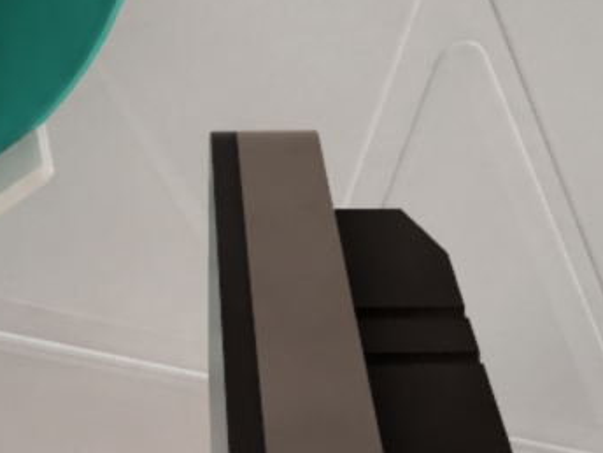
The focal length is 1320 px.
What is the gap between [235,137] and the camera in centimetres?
8.0

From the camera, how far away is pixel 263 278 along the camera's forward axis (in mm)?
68

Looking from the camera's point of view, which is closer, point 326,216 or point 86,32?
point 326,216

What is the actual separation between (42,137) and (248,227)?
0.268ft

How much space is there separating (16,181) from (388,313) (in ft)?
0.26

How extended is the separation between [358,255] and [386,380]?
0.038ft

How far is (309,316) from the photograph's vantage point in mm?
65

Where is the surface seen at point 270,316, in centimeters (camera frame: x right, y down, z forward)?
(-0.2, 0.4, 6.5)

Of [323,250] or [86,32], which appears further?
[86,32]

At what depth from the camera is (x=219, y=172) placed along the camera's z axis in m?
0.08

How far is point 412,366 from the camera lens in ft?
0.23

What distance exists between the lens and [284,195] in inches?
2.94

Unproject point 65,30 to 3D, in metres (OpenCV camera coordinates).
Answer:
(-0.027, -0.022, 0.150)

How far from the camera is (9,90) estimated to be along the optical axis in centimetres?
15.4

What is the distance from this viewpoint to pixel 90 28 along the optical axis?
0.474 ft

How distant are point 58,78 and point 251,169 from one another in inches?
2.95

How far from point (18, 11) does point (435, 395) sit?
111mm

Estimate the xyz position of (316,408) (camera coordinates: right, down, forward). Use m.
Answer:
(0.001, 0.008, 0.059)

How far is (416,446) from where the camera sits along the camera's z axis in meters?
0.06

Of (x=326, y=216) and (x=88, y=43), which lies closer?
(x=326, y=216)
